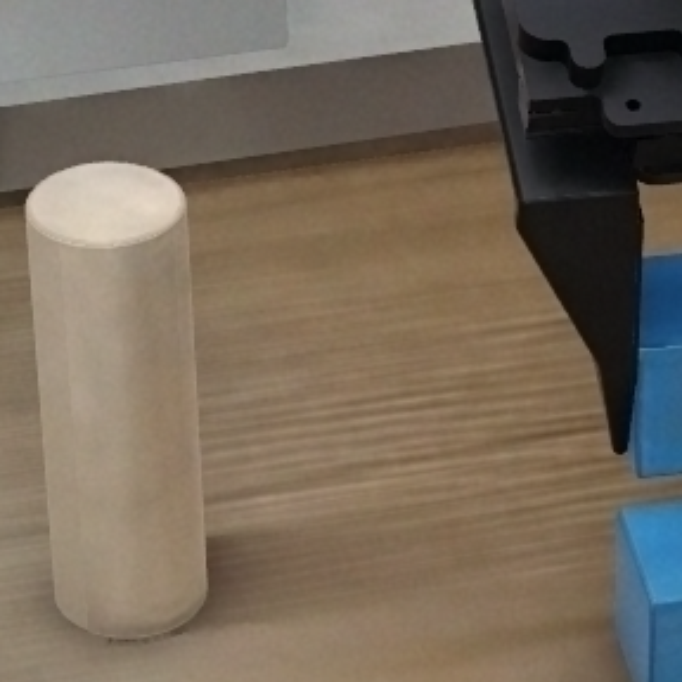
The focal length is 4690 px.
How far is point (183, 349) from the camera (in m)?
0.870
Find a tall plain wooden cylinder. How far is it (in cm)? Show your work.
Position in the image: (138, 460)
Opposite edges: (102, 163), (134, 639)
Size in pixels = sqrt((134 - 102)^2 + (639 - 163)^2) = 477 px
Physical size: about 9.4 cm
Distance = focal length * physical size / size in pixels = 4690 * 9.4 / 477 = 92.4 cm
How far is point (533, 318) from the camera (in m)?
0.993
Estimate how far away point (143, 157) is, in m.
1.043
